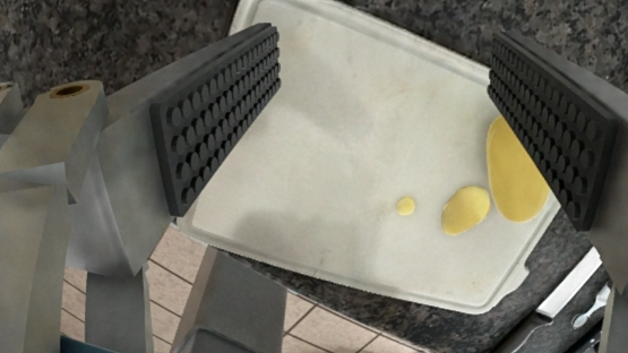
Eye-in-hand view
Is the yellow potato slice near (x=456, y=222) small enough across to fit a 2.6 centimeters opening? Answer: No
Work out how far the large knife near (x=569, y=287) is from the camera's viewpoint. (in centimeters) Answer: 46.8
Say the depth of the yellow potato slice near (x=456, y=222). (in centimeters) Answer: 40.8
